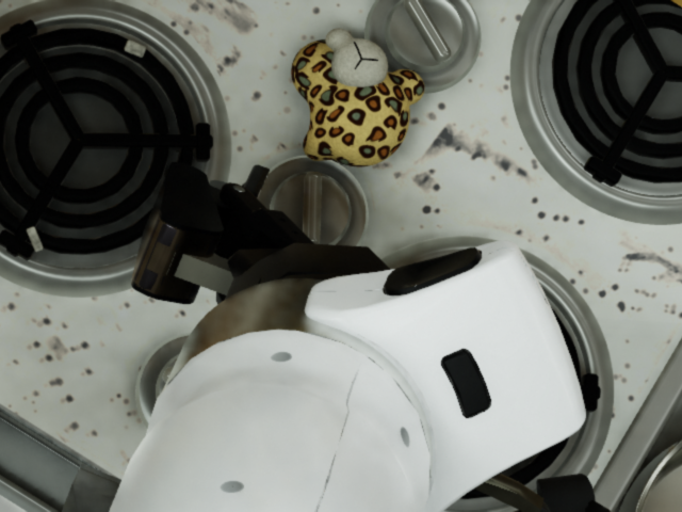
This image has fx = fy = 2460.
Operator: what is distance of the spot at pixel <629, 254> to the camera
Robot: Around 110.3 centimeters
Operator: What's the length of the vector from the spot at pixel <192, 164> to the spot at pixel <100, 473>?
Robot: Around 28.2 centimeters
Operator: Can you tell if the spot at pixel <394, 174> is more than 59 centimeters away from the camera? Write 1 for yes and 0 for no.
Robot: 1
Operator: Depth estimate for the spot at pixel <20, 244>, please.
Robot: Around 105.4 centimeters
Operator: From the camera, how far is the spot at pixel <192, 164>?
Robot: Around 108.2 centimeters
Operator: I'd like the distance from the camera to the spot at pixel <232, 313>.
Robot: Around 76.2 centimeters
